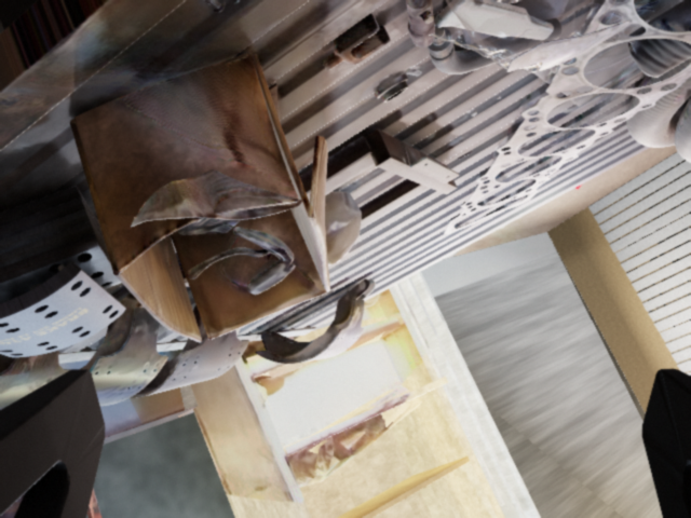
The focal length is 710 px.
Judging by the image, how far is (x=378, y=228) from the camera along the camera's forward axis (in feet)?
4.918

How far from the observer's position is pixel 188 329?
92.7 cm

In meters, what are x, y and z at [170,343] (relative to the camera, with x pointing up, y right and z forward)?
(-0.200, -0.414, 1.664)

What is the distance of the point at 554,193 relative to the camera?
6.514 ft

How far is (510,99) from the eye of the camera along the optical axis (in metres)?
1.115

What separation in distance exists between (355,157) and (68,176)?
0.398 m

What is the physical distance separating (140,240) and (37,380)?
52.6 cm

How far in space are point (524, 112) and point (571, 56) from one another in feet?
2.004

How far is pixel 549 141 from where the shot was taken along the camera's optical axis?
4.735 feet

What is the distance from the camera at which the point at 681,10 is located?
956mm

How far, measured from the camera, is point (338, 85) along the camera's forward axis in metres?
0.841

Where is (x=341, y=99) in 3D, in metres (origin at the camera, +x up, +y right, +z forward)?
(0.194, -0.005, 0.861)

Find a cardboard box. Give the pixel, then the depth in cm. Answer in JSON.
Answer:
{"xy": [177, 168], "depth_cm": 63.2}

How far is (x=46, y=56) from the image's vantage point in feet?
1.853

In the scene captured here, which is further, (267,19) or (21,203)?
(21,203)

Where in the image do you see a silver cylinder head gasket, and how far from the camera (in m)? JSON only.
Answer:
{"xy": [645, 98], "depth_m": 1.128}

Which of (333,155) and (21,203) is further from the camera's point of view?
(333,155)

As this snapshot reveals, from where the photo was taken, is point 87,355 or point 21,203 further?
point 87,355

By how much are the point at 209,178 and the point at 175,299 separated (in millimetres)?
346
